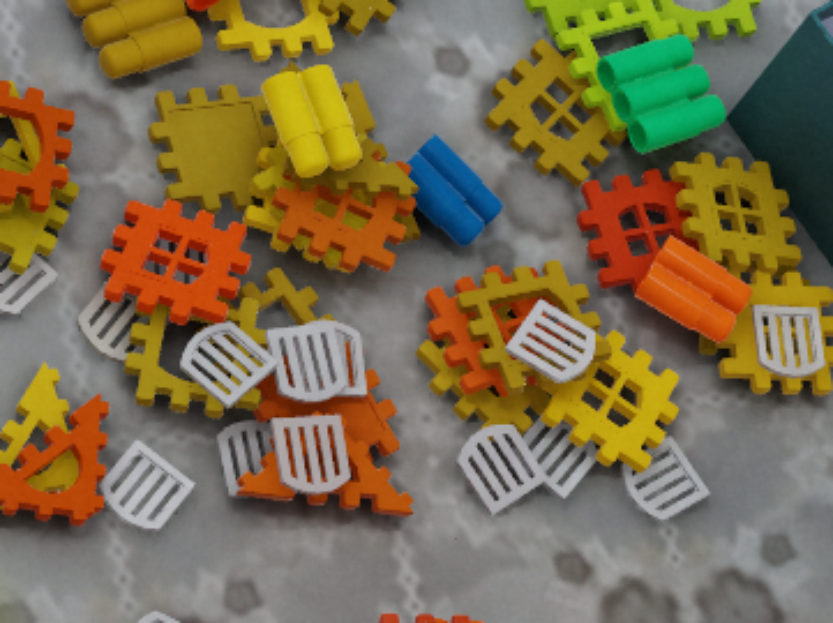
Q1. Ignore everything else; how wide is the green toy block at [658, 86], in centimetres? Reply in plain English.
A1. Close to 4cm.

Q2. At what distance from the camera does the green toy block at [658, 86] appear, in centimetres? Reply in plain English.
A2. The depth is 228cm.

